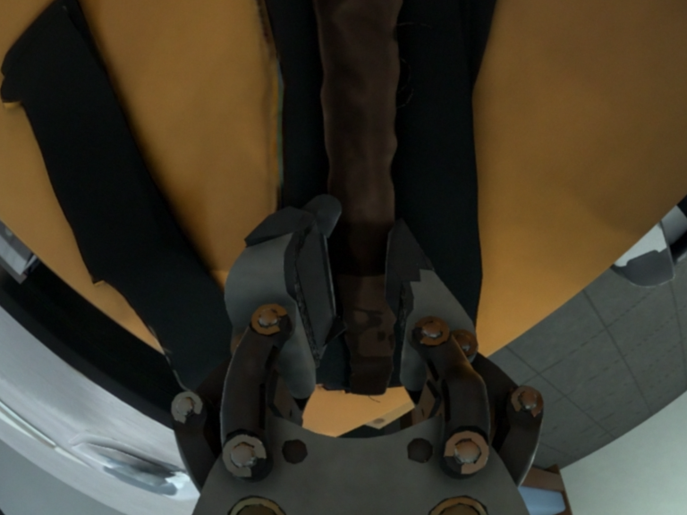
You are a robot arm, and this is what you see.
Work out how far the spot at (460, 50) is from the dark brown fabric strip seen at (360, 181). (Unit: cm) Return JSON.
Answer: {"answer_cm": 5.8}
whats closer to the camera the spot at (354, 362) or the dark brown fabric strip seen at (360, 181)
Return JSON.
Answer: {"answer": "dark brown fabric strip seen at (360, 181)"}
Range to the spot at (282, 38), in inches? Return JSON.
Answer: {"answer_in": 3.9}
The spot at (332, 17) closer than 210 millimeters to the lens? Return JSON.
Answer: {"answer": true}
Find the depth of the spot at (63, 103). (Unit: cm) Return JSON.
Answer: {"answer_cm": 11.1}
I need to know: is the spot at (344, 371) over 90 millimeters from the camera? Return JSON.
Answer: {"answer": true}
